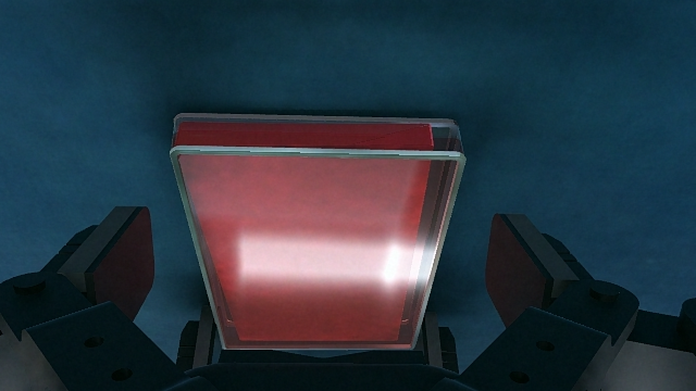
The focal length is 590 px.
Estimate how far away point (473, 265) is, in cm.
21.6
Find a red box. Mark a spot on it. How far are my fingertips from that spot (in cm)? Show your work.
Where the fingertips would meet: pixel (322, 234), depth ≈ 15.5 cm
Red box: pixel (368, 126), depth ≈ 15.3 cm
Ahead = object depth - fingertip depth = 15.3 - 15.5 = -0.2 cm
Right of the fingertips ≈ 1.2 cm
Down from the fingertips ≈ -2.8 cm
Straight-line distance = √(ahead² + right² + down²) = √((-0.2)² + 1.2² + (-2.8)²) = 3.1 cm
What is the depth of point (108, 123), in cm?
15.6
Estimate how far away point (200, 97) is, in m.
0.15
